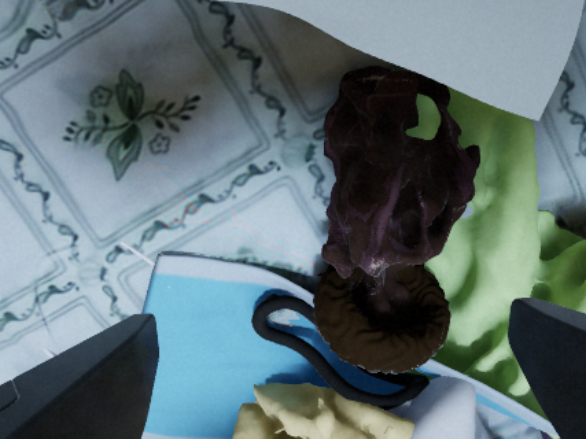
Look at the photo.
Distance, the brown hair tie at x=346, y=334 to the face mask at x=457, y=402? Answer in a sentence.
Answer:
The direct distance between the brown hair tie at x=346, y=334 and the face mask at x=457, y=402 works out to 52 millimeters.
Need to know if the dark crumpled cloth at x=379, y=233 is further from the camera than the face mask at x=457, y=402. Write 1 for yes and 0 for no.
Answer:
0
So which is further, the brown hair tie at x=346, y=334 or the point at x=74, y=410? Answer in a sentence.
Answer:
From the camera's viewpoint, the farther of the brown hair tie at x=346, y=334 and the point at x=74, y=410 is the brown hair tie at x=346, y=334.
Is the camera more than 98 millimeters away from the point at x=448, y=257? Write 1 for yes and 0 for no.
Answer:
1
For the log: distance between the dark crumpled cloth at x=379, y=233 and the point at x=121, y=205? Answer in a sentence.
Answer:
Measured point to point, the dark crumpled cloth at x=379, y=233 and the point at x=121, y=205 are 110 millimeters apart.
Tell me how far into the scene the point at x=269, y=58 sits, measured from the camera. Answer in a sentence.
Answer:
In this image, the depth of the point at x=269, y=58 is roughly 199 millimeters.
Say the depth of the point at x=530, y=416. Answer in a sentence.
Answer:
The distance from the camera to the point at x=530, y=416 is 201 millimeters.
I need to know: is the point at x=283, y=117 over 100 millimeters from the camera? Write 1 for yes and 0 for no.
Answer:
1
